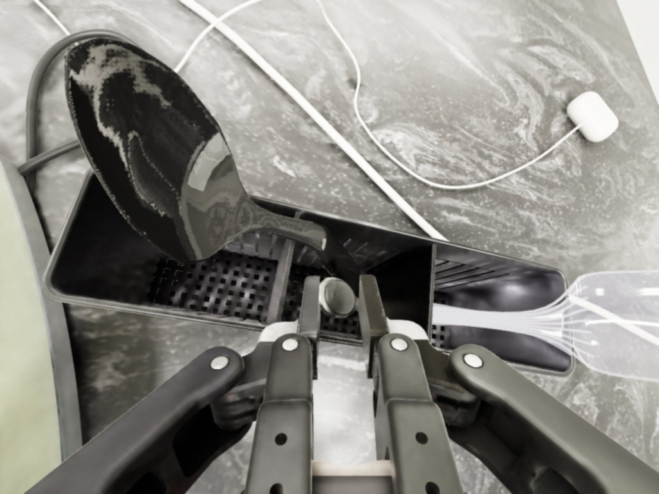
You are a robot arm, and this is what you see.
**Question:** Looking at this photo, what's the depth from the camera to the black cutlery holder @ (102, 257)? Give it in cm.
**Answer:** Estimated at 15.1 cm.

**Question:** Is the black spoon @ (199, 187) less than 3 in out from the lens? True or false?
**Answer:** false

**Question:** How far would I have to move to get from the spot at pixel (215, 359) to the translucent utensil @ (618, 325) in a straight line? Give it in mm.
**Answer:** They're about 199 mm apart.

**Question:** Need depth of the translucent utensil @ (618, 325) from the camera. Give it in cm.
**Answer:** That's 16.0 cm.

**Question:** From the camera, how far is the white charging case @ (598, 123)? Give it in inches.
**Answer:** Around 14.1 in.

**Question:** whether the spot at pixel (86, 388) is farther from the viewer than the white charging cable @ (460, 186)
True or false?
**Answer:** false

